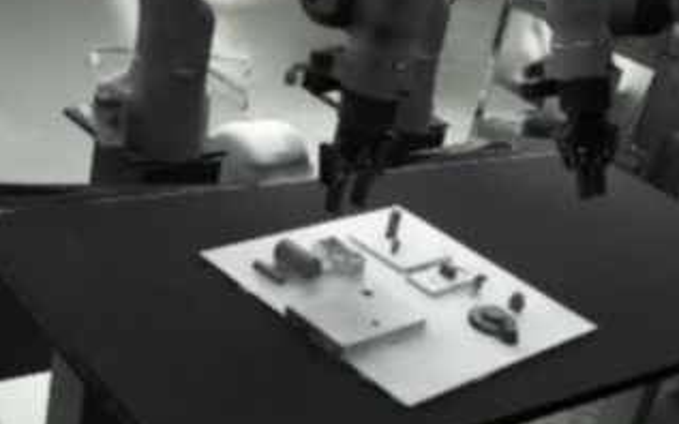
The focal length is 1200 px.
In terms of distance from the camera, by what margin does the spot at pixel x=489, y=127 exceed the large gray gear at pixel x=500, y=324? 1.77 metres.
How far away from the viewer does the spot at pixel x=125, y=386 sit? 1.28 metres.
Give me the range from the camera to the white task board at pixel x=373, y=324. 1.47 metres.
Tell me the distance from the camera to the spot at pixel x=592, y=243. 1.87 metres.
